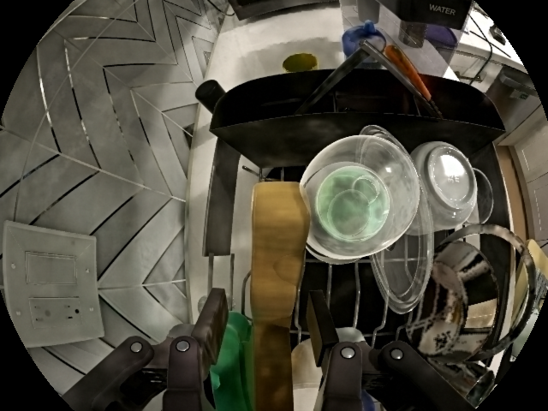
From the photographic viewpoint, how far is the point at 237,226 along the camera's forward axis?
32.0 centimetres

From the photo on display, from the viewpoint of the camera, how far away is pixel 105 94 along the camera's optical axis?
0.177 m

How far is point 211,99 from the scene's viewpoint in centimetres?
28.2

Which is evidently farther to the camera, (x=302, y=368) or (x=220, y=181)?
(x=220, y=181)

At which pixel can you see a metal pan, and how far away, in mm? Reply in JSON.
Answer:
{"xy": [473, 307], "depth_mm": 79}

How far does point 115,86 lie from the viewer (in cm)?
19.0

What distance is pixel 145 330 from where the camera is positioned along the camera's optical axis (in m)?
0.209

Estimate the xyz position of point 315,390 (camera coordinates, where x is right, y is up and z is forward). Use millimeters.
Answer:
(32, -143, 103)

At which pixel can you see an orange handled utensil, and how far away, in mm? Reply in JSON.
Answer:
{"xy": [397, 56], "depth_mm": 101}

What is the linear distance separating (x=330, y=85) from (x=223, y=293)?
0.179m

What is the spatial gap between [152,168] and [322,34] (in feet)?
1.679

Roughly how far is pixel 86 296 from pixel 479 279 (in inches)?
14.90

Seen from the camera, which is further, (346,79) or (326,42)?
(326,42)

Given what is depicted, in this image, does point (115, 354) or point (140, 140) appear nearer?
point (115, 354)

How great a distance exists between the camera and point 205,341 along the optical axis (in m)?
0.062

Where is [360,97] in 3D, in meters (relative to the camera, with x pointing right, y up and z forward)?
(0.090, 0.113, 0.171)

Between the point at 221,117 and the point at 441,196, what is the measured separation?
0.679 ft

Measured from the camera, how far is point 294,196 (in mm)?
82

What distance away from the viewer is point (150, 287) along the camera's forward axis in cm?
24.2
